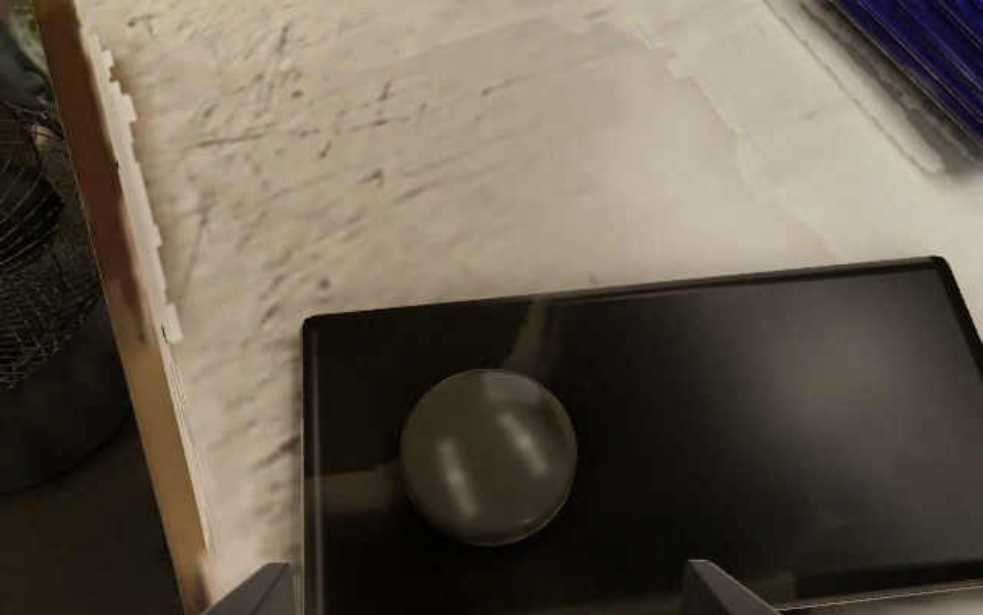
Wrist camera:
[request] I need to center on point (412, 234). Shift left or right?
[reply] left
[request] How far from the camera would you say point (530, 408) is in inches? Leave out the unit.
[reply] 7.1
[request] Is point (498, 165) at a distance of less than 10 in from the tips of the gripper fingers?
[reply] yep
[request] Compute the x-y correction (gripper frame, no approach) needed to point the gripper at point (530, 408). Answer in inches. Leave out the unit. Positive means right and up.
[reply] 0.4, -0.5
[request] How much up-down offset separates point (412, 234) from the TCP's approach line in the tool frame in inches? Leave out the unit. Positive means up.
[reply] 0.3
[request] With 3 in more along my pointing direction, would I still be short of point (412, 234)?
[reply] yep
